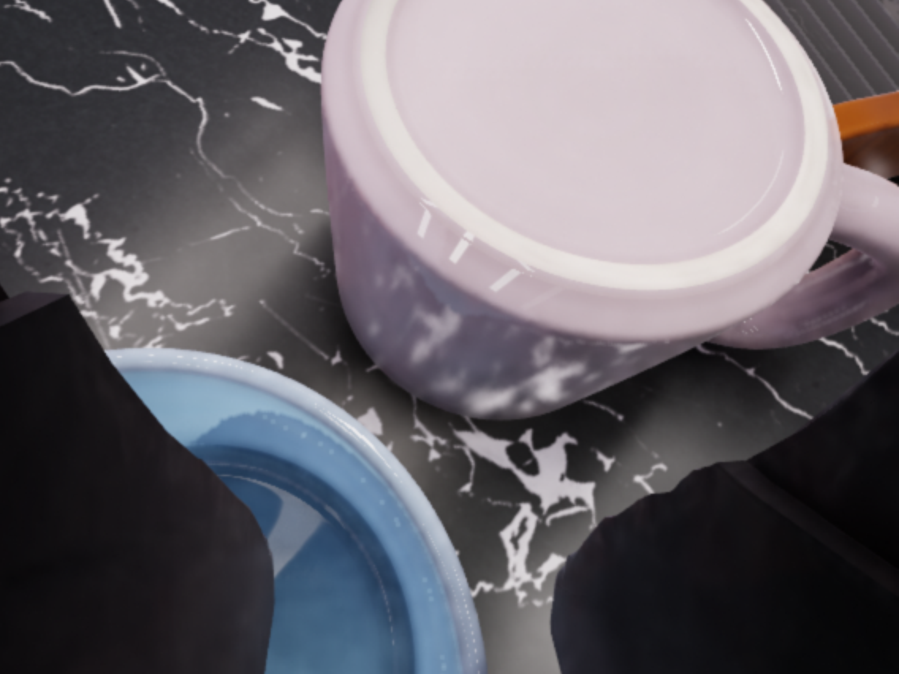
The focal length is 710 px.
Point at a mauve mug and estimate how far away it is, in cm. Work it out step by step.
Position in the image: (493, 159)
Edge pixels: (329, 211), (819, 78)
Apparent span = √((819 − 329)² + (211 − 78)²) = 508 px
Real span ≈ 9.9 cm
Distance = focal length × real span ÷ apparent span = 710 × 9.9 ÷ 508 = 13.8 cm
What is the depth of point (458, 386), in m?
0.163
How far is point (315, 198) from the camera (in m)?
0.216
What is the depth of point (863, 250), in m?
0.148
